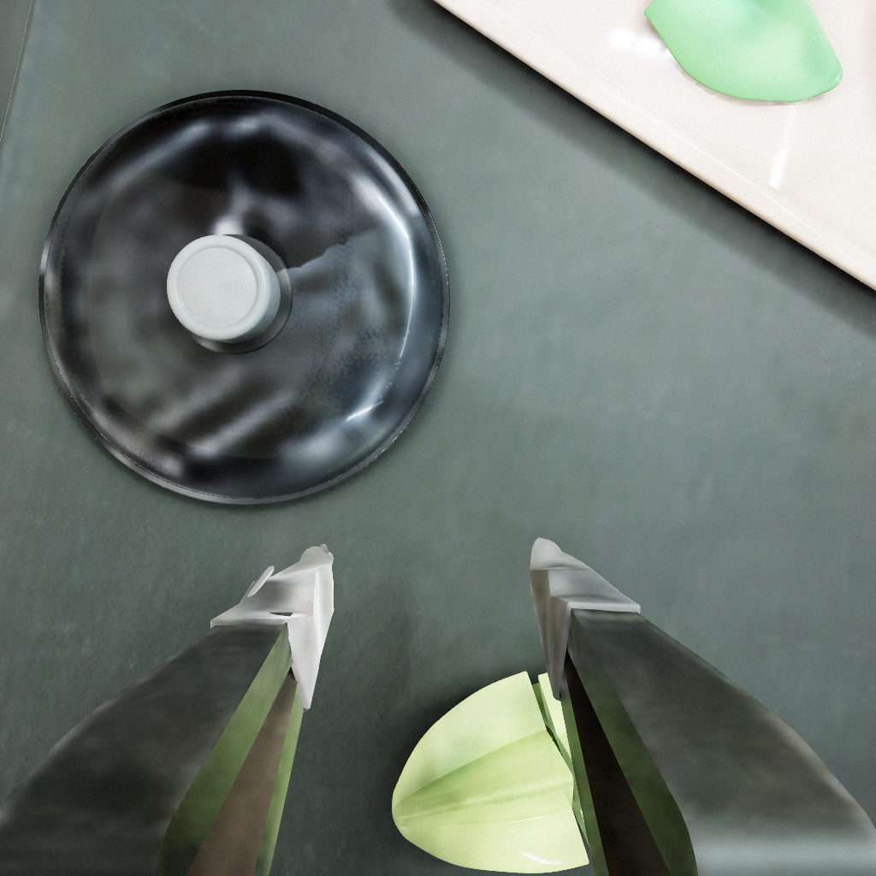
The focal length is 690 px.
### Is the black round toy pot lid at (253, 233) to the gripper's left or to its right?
That's left.

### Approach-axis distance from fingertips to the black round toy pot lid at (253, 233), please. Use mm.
Approximately 76 millimeters.

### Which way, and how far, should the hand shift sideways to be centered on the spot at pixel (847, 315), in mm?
121 millimeters to the right.

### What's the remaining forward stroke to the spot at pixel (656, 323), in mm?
About 78 millimeters along the axis.

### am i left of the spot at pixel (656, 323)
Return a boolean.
True

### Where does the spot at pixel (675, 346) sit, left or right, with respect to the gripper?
Confirmed: right.

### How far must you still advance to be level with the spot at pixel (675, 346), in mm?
74 millimeters ahead.

